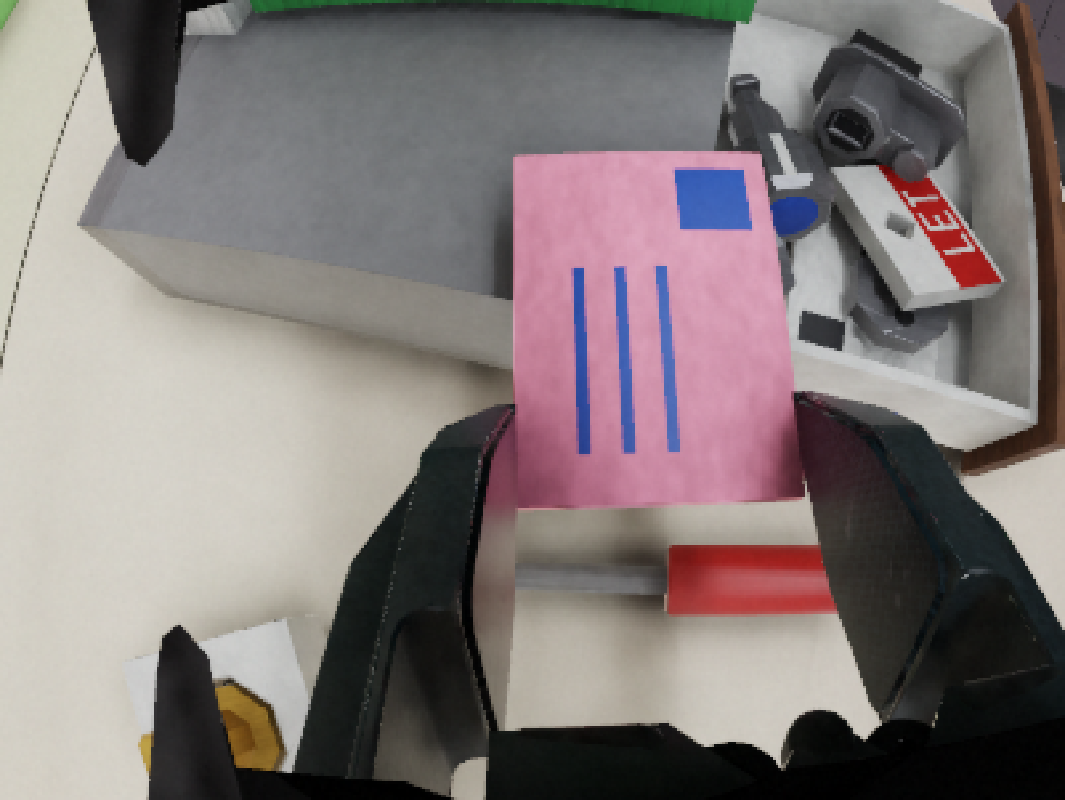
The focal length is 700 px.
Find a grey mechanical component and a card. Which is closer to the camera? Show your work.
Grey mechanical component: at (885, 126), depth ≈ 16.4 cm
Card: at (673, 413), depth ≈ 10.9 cm
Depths: 10.9 < 16.4
Answer: card
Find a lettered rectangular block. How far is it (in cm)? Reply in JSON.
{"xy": [930, 237], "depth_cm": 16.4}
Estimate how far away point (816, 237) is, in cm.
18.0
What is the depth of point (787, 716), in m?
0.167
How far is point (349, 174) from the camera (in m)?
0.145
